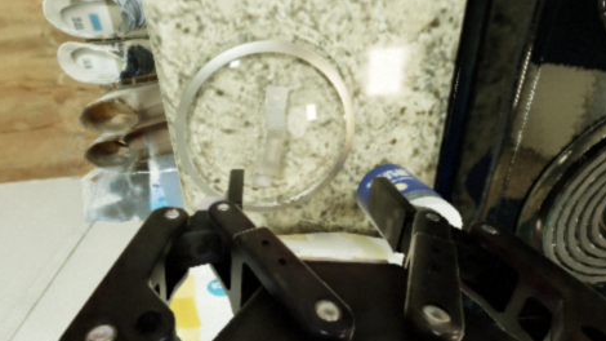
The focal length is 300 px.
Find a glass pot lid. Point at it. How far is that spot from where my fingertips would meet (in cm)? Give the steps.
Where the fingertips would meet: at (306, 182), depth ≈ 16.8 cm
Glass pot lid: at (261, 98), depth ≈ 26.9 cm
Ahead = object depth - fingertip depth = 26.9 - 16.8 = 10.1 cm
Right of the fingertips ≈ -2.6 cm
Down from the fingertips ≈ -6.6 cm
Straight-line distance = √(ahead² + right² + down²) = √(10.1² + (-2.6)² + (-6.6)²) = 12.3 cm
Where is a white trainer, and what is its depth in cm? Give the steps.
Pixel: (119, 61)
Opposite edges: (105, 41), (108, 82)
Size in pixels = √((108 - 105)² + (82 - 41)²) = 41 px
Physical size ≈ 8.0 cm
Distance = focal length × physical size / size in pixels = 300 × 8.0 / 41 = 58.5 cm
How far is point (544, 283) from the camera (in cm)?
8.8
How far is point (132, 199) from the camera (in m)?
0.59
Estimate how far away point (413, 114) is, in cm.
30.6
